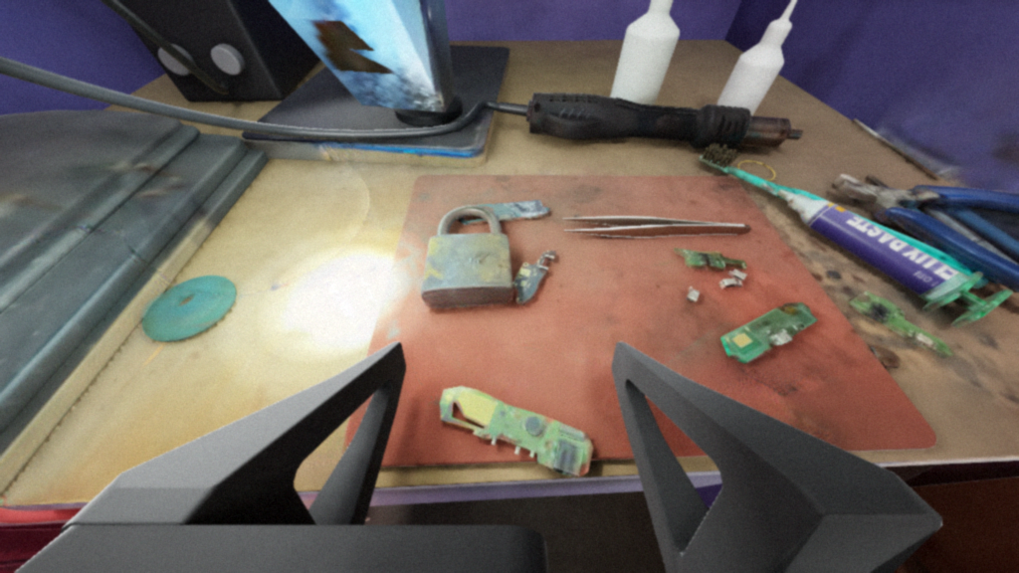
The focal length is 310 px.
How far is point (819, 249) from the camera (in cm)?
19.9
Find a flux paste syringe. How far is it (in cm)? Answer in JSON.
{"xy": [849, 226], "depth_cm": 18.8}
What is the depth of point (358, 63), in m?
0.176
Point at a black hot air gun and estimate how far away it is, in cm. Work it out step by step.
Location: (734, 120)
Opposite edges: (498, 110), (803, 133)
Apparent span = sqrt((803 - 498)^2 + (133 - 110)^2) = 306 px
True span ≈ 25.6 cm
Depth = focal length * true span / apparent span = 310 * 25.6 / 306 = 25.9 cm
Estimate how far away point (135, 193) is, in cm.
19.7
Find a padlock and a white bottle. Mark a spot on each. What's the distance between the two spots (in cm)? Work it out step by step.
Padlock: pixel (461, 258), depth ≈ 16.1 cm
White bottle: pixel (751, 72), depth ≈ 25.9 cm
Offset in the image plane ≈ 28.4 cm
Depth offset = 25.9 - 16.1 = 9.8 cm
Total distance = sqrt(offset in the image plane^2 + depth offset^2) = sqrt(28.4^2 + 9.8^2) = 30.0 cm
